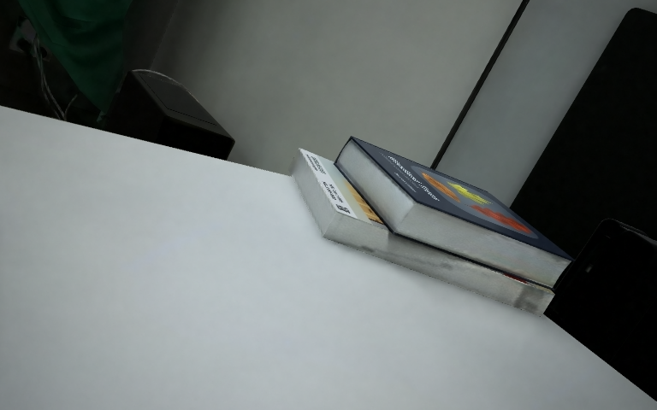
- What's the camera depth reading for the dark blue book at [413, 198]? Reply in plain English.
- Relative to the camera, the dark blue book at [413, 198] sits at a depth of 0.712 metres.
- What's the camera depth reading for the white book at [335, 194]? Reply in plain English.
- Relative to the camera, the white book at [335, 194] sits at a depth of 0.760 metres.
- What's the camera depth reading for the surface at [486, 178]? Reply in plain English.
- Relative to the camera, the surface at [486, 178] sits at a depth of 1.376 metres.
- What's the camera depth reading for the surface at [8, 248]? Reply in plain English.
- Relative to the camera, the surface at [8, 248] sits at a depth of 0.418 metres.
